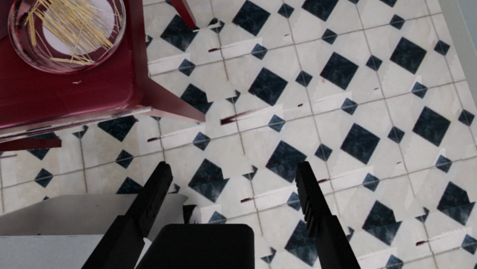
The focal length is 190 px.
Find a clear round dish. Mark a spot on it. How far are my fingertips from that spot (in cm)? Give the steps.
Where the fingertips would meet: pixel (234, 172), depth ≈ 12.5 cm
Clear round dish: pixel (22, 0), depth ≈ 26.7 cm
Forward = object depth - fingertip depth = 26.7 - 12.5 = 14.2 cm
Right of the fingertips ≈ -31.0 cm
Down from the fingertips ≈ -19.2 cm
Straight-line distance = √(forward² + right² + down²) = √(14.2² + (-31.0)² + (-19.2)²) = 39.1 cm
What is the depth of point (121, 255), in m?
0.08
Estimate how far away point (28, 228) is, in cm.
42.7
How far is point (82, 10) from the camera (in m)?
0.27
